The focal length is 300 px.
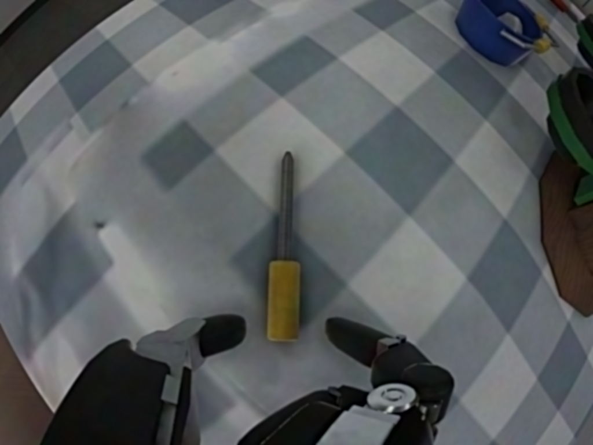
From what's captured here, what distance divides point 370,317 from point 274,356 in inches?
2.20

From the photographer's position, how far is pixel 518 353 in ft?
0.503

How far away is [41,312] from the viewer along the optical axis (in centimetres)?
14.1

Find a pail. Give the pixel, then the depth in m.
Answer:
(487, 42), 0.189 m

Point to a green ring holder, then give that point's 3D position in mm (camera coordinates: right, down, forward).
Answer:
(575, 149), at (155, -41, 113)

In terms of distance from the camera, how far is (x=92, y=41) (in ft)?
0.617

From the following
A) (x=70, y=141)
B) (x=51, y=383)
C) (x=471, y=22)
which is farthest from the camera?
(x=471, y=22)

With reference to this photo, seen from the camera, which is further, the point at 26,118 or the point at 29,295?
the point at 26,118

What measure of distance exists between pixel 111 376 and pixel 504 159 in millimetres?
252

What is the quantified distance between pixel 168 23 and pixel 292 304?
0.232 metres

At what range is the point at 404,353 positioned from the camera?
9.1 centimetres

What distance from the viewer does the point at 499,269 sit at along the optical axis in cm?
16.5

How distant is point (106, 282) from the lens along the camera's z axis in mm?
150

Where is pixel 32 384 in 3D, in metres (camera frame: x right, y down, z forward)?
(-0.183, 0.112, 0.130)

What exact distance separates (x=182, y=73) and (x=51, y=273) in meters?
0.161

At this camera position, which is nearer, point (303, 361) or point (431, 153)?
point (303, 361)

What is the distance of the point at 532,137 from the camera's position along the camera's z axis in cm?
19.1

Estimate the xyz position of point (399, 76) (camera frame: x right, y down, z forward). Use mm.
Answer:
(74, -105, 191)

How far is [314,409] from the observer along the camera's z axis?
61mm
